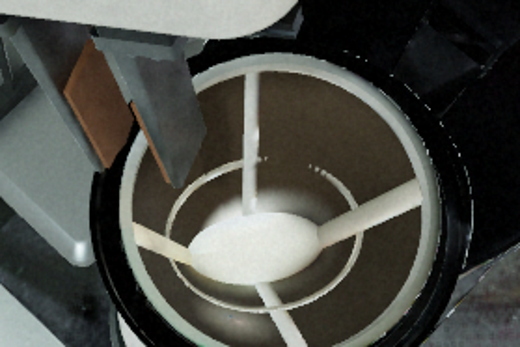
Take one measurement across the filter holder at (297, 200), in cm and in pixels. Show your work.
True span ≈ 12.6 cm
Opposite edges: (170, 324), (393, 101)
Span in pixels = √((393 - 170)² + (324 - 101)²) = 315 px
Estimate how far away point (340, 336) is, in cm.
34.8
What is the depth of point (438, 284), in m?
0.354
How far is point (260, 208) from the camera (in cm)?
42.5
